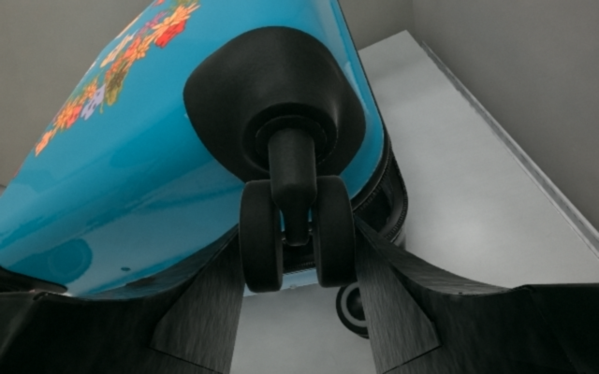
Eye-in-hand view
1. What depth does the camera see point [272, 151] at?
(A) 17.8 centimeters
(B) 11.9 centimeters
B
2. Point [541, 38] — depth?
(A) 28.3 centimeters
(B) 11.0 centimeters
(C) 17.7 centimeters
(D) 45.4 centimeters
A
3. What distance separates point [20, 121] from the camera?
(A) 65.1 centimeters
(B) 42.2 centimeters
A
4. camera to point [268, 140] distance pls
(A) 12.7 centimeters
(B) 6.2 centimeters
A
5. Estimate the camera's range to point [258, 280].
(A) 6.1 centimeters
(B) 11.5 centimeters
B
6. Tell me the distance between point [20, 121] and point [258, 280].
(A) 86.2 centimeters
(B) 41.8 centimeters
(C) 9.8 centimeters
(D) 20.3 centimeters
A
